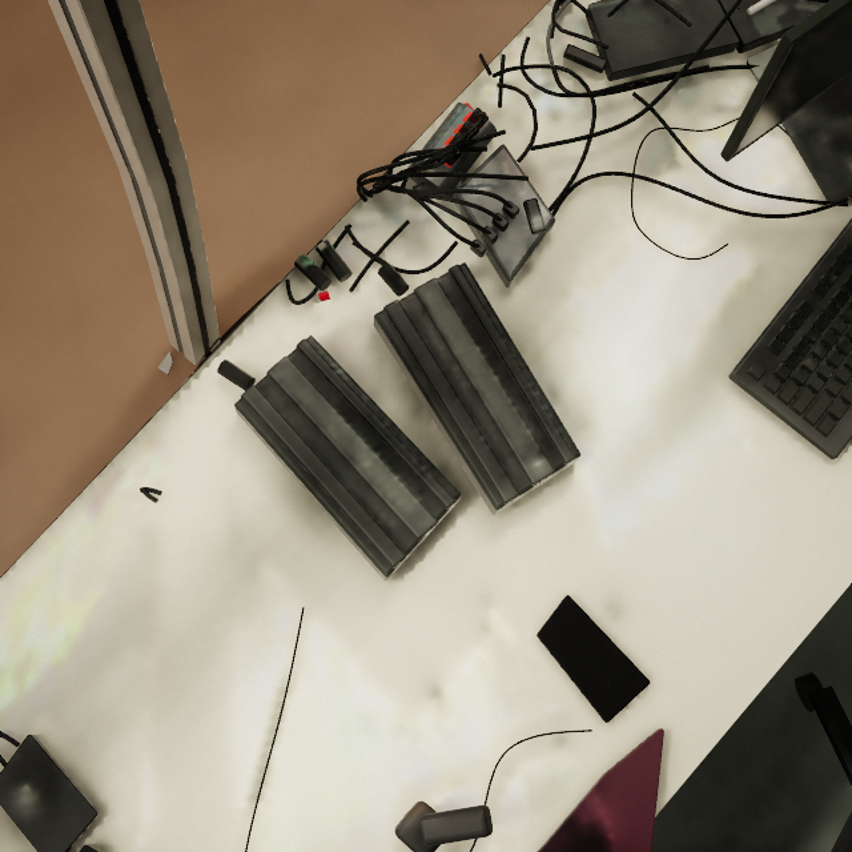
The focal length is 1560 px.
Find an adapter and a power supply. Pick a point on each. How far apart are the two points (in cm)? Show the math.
Adapter: at (41, 800), depth ≈ 159.3 cm
Power supply: at (471, 397), depth ≈ 167.7 cm
Offset in the image plane ≈ 60.7 cm
Depth offset = 167.7 - 159.3 = 8.4 cm
Total distance = √(offset in the image plane² + depth offset²) = √(60.7² + 8.4²) = 61.3 cm
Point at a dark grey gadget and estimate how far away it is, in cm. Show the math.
Position in the image: (461, 823)
Edges: (396, 826), (492, 826)
Size in the image = 492 - 396 = 96 px
Real size ≈ 9.6 cm
Depth = focal length · real size / size in the image = 1560 · 9.6 / 96 = 156.0 cm
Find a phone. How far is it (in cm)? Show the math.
Position in the image: (571, 635)
Edges: (548, 617), (628, 702)
Size in the image = √((628 - 548)² + (702 - 617)²) = 117 px
Real size ≈ 12.3 cm
Depth = focal length · real size / size in the image = 1560 · 12.3 / 117 = 164.0 cm
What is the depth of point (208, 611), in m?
1.663
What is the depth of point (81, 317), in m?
1.714
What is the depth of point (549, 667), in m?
1.671
